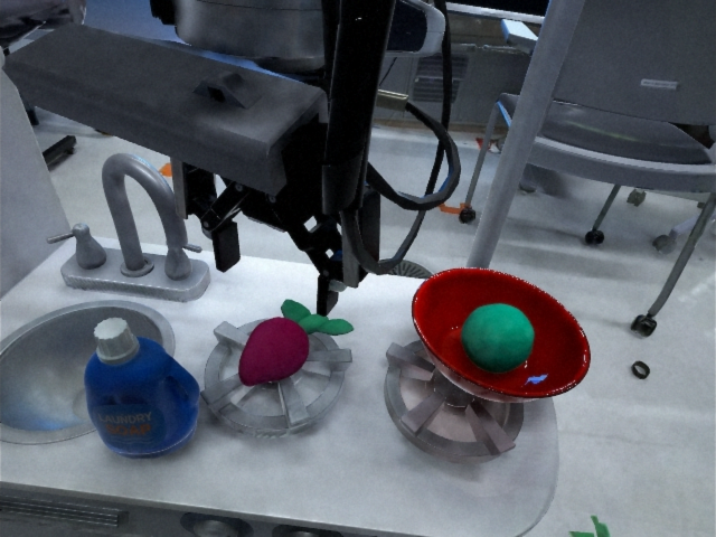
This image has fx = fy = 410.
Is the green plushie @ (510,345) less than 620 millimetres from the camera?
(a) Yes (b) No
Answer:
(a)
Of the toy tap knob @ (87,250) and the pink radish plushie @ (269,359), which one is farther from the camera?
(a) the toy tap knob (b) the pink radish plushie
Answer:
(a)
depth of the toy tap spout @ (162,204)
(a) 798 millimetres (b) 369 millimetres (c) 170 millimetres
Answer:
(b)
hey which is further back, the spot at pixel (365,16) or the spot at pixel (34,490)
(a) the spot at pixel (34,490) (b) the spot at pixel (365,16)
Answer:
(a)
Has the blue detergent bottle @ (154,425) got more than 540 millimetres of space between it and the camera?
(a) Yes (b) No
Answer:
(b)
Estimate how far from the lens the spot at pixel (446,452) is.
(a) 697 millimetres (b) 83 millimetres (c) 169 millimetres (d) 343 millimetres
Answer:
(d)
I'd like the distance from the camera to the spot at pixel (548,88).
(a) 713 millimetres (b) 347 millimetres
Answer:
(b)
